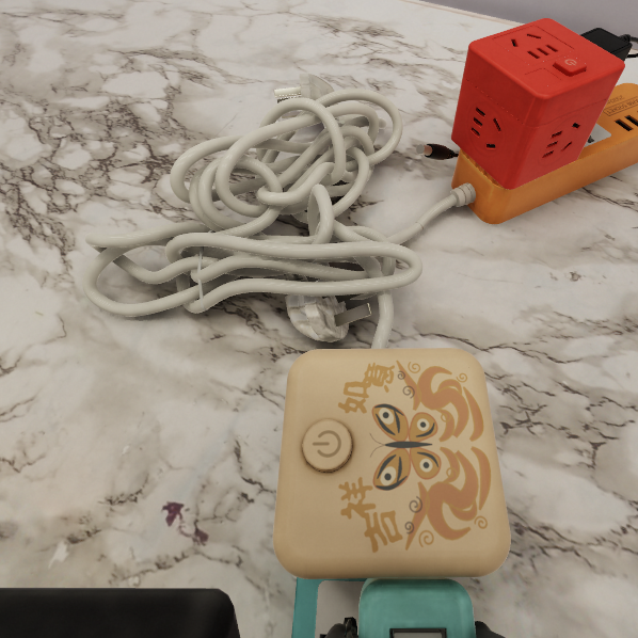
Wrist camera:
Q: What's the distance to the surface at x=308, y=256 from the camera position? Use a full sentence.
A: The depth of the surface at x=308, y=256 is 19.5 centimeters.
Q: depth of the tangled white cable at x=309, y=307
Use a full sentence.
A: Seen from the camera, the tangled white cable at x=309, y=307 lies at a depth of 20.9 centimeters.
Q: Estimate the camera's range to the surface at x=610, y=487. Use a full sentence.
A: From the lens, the surface at x=610, y=487 is about 17.7 centimeters away.
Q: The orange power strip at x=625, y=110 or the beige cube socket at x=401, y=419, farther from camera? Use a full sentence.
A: Comparing the orange power strip at x=625, y=110 with the beige cube socket at x=401, y=419, the object at greater depth is the orange power strip.
